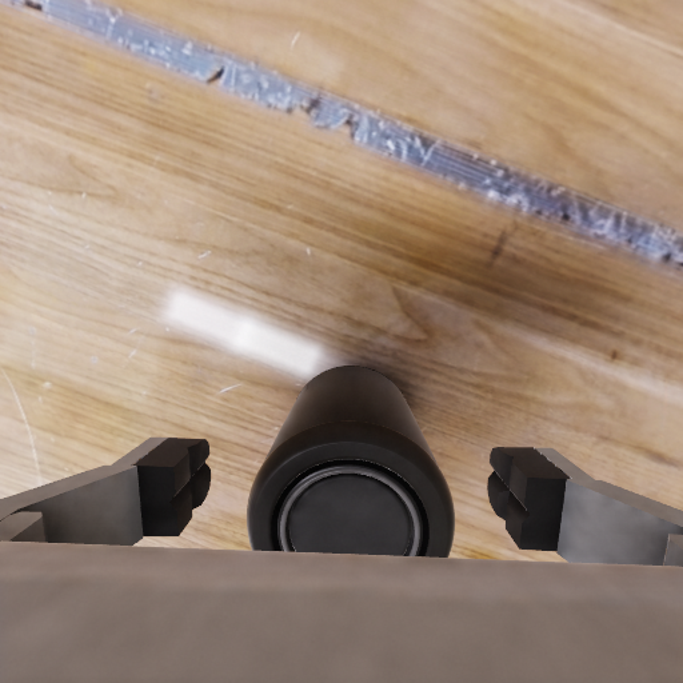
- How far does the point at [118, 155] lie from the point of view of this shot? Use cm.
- 19.2 cm.
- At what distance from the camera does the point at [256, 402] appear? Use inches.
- 8.4 in.
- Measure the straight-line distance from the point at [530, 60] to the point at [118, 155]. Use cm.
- 25.0 cm.
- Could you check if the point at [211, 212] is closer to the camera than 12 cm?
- No.
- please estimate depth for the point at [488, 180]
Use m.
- 0.187 m.
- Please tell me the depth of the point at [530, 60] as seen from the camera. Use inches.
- 7.0 in.
